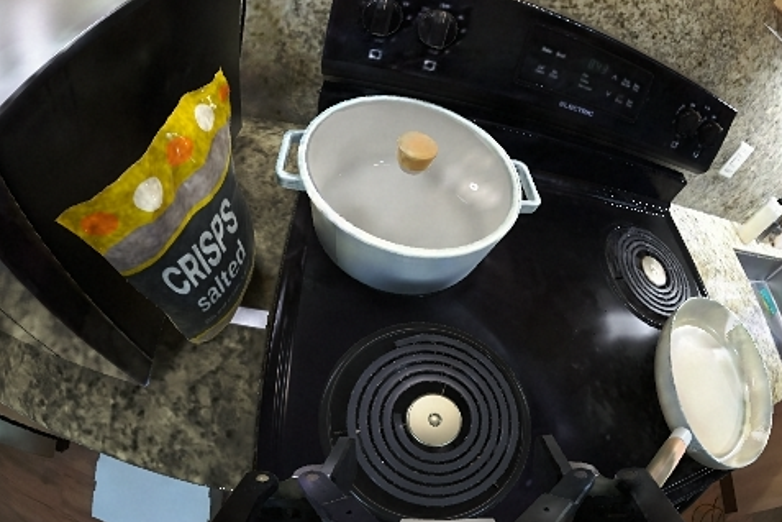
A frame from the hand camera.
Is the cookware located at 466,183 positioned to the left or right of the gripper in this frame?
Options: right | left
=> right
fingertips to the cookware located at 466,183, forward component along the gripper's axis only?
Options: 21.7 cm | 103.3 cm | 9.9 cm | 47.3 cm
=> 21.7 cm
To reach the white pot located at 336,245, how far do I go left or right, up or down, forward or back?
Options: 10.7 cm right, 10.7 cm down, 19.1 cm forward | 10.7 cm right, 10.7 cm up, 19.1 cm forward | 10.7 cm left, 10.7 cm up, 19.1 cm forward | 10.7 cm left, 10.7 cm down, 19.1 cm forward
=> 10.7 cm left, 10.7 cm up, 19.1 cm forward
In the approach direction, what's the distance between the fingertips and the spot at pixel 571,319?
Options: 13.6 cm | 20.6 cm | 8.9 cm | 31.4 cm
=> 31.4 cm
What's the lateral misalignment of the snack bag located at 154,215 relative to the jaws?
Options: 19.9 cm left | 19.9 cm right
=> 19.9 cm left
Which way should the end effector shift to line up with the spot at pixel 571,319, left or right?
Options: left | right
=> right
How far apart are the fingertips and the spot at pixel 531,268?
Options: 37.7 cm | 99.7 cm | 23.2 cm | 61.3 cm
=> 37.7 cm
